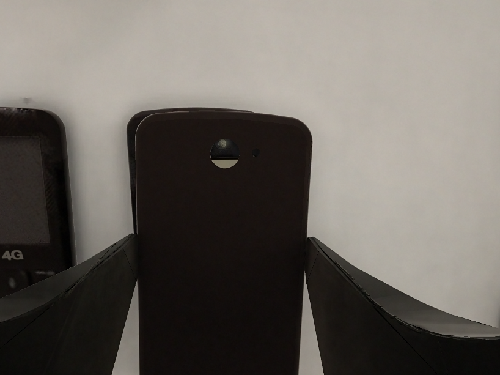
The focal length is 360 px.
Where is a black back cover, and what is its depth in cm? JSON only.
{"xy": [249, 302], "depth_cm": 14.8}
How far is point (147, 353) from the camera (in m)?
0.151
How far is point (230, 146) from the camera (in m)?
0.177
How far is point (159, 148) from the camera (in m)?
0.138
